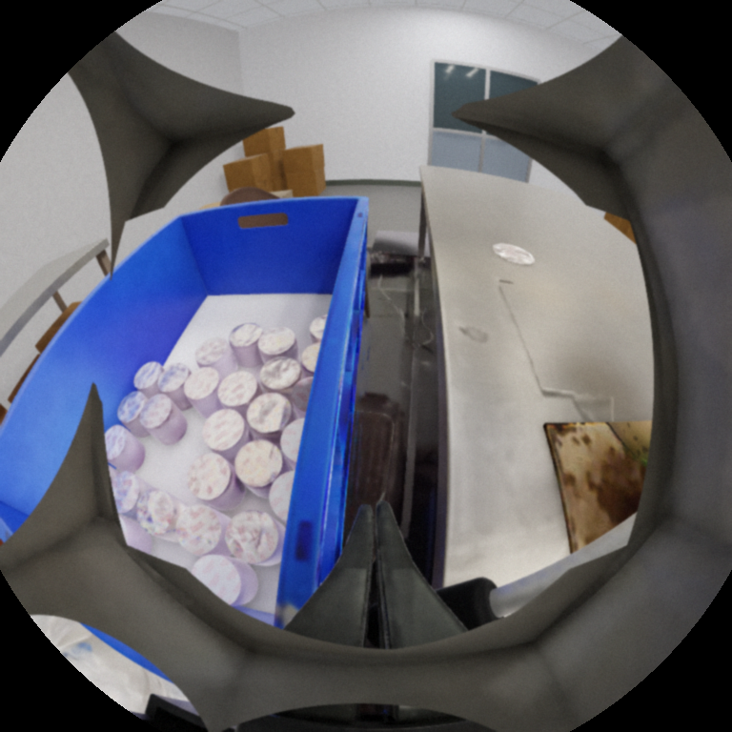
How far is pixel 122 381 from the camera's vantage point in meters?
0.366

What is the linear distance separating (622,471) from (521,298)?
252 millimetres

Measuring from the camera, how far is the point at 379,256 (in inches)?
65.80

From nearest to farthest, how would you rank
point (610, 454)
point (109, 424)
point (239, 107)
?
point (239, 107) < point (610, 454) < point (109, 424)

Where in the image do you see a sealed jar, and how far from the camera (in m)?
[161, 414], 0.346 m

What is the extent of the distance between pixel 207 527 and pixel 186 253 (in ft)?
1.799

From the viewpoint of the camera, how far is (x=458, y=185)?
0.808 m

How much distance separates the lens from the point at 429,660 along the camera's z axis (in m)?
0.010

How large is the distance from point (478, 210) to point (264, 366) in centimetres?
61.5

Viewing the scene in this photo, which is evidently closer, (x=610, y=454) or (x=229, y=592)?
(x=610, y=454)

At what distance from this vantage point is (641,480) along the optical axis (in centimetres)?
15.8

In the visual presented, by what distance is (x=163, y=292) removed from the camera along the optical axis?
46.2 centimetres

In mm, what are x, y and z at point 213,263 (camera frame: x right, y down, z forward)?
(-345, -231, 561)

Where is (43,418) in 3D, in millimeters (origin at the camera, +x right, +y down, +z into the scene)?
(-421, 69, 200)

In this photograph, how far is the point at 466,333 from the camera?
11.55 inches

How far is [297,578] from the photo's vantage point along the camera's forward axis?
113mm

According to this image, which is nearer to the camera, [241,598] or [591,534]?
[591,534]

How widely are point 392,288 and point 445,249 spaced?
143.2 cm
